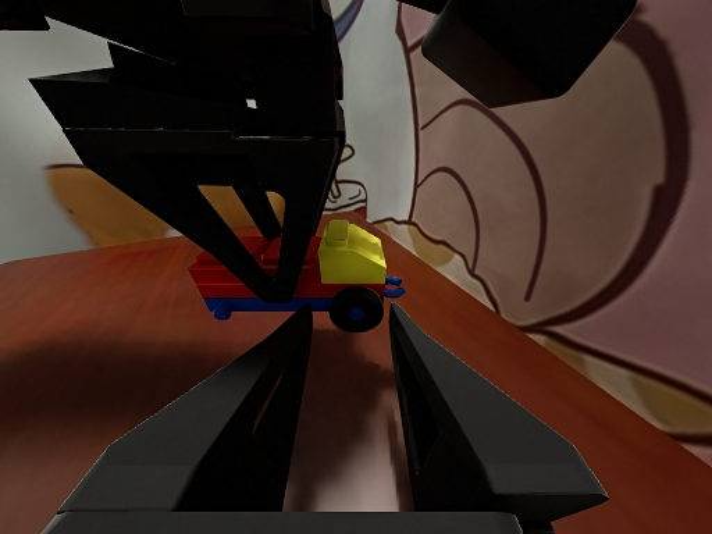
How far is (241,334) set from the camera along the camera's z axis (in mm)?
214

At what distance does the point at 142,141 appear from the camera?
51mm

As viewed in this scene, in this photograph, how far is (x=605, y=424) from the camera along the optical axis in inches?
5.85

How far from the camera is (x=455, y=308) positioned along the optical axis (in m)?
0.246

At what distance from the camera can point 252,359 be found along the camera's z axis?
6.2 cm

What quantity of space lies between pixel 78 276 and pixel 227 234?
0.407 metres

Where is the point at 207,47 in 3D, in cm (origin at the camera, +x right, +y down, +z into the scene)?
(-4.7, -6.9, 6.6)

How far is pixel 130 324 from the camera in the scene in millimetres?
225

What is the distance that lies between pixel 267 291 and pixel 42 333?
12.12 inches

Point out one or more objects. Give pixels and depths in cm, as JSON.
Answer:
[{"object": "black wheel", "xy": [359, 295], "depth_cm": 9.9}]

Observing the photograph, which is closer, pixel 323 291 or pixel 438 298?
pixel 323 291

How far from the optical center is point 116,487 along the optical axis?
0.107 ft

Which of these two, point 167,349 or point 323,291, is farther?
point 167,349

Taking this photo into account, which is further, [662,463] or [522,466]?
[662,463]

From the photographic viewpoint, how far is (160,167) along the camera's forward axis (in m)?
0.061

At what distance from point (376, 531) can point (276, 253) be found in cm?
9.6

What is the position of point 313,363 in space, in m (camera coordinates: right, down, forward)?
(-0.038, 0.086, 0.188)

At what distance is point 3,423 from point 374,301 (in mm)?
281
